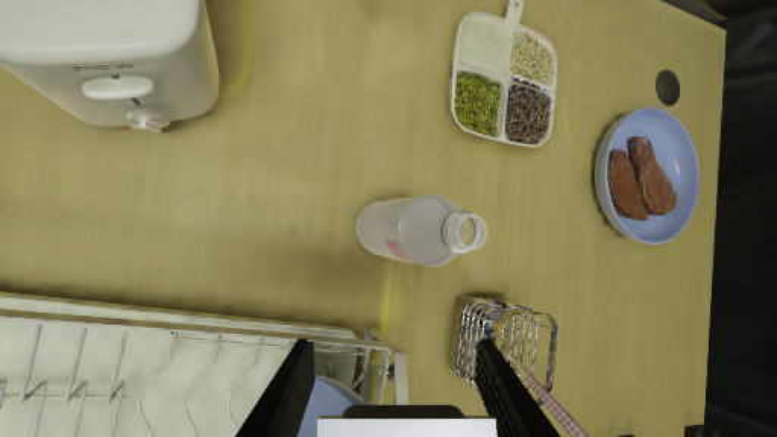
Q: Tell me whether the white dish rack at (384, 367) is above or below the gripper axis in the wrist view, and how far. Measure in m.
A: Down by 0.111 m.
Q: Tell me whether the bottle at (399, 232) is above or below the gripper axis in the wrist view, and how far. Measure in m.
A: Up by 0.030 m.
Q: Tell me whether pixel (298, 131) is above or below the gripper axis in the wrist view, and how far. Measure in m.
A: Up by 0.120 m.
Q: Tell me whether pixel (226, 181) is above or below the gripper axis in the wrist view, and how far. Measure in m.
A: Up by 0.067 m.
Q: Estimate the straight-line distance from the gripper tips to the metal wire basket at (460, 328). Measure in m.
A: 0.316 m.
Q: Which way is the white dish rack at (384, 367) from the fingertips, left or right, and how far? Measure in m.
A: Left by 0.006 m.
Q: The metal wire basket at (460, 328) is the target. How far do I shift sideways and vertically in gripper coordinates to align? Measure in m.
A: Right by 0.089 m, down by 0.123 m.
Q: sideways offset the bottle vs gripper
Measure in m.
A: Right by 0.007 m.
